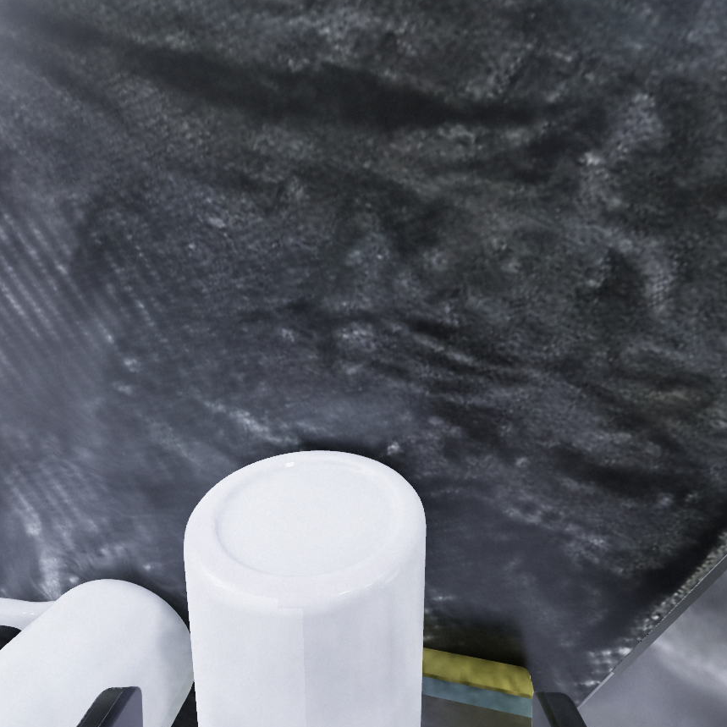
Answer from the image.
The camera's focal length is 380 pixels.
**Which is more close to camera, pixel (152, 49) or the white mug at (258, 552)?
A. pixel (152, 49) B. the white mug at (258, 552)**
B

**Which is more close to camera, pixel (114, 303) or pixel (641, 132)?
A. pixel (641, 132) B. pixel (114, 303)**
A

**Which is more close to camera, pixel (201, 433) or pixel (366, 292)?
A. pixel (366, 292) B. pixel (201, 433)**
A

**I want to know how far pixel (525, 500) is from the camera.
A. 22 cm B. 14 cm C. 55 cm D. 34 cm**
B

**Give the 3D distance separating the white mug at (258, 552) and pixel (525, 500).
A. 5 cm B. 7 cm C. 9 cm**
C

